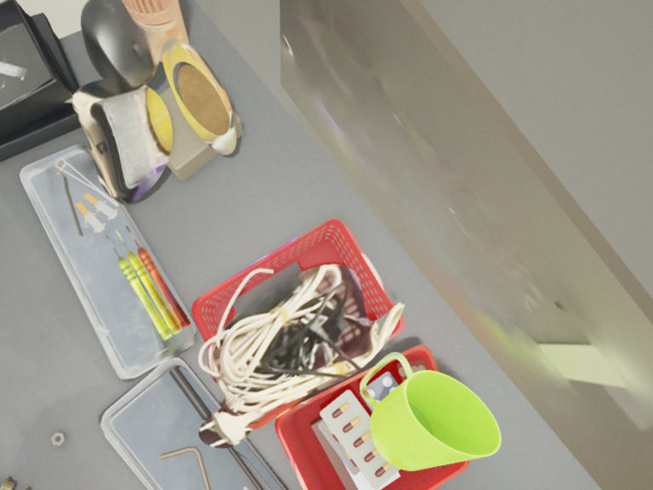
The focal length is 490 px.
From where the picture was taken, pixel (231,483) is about 481 mm away.
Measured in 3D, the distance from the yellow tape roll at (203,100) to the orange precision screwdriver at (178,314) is 224 mm.
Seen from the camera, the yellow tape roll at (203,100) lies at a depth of 514 mm.
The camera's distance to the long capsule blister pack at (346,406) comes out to 473 mm.
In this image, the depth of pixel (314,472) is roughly 482 mm.
